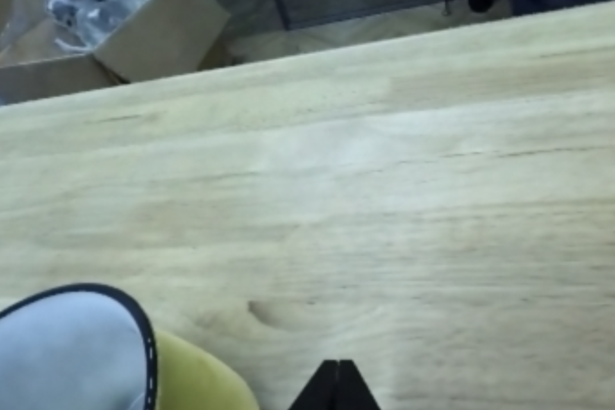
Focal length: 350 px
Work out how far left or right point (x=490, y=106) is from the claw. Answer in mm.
Something like 106 mm right.
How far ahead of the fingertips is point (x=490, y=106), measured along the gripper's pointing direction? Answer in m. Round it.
Roughly 0.17 m.
